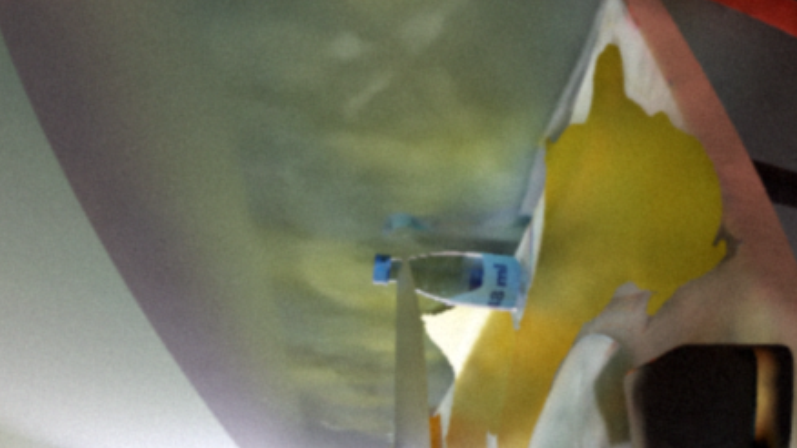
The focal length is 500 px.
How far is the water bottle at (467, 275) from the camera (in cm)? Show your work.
Physical size ~ 5.7 cm
Opposite edges: (464, 307), (470, 251)
Apparent size = sqrt((470 - 464)**2 + (307 - 251)**2) = 56 px
Distance = focal length * physical size / apparent size = 500 * 5.7 / 56 = 50.9 cm
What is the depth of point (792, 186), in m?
0.316
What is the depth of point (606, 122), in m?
0.314
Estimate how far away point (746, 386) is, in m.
0.139
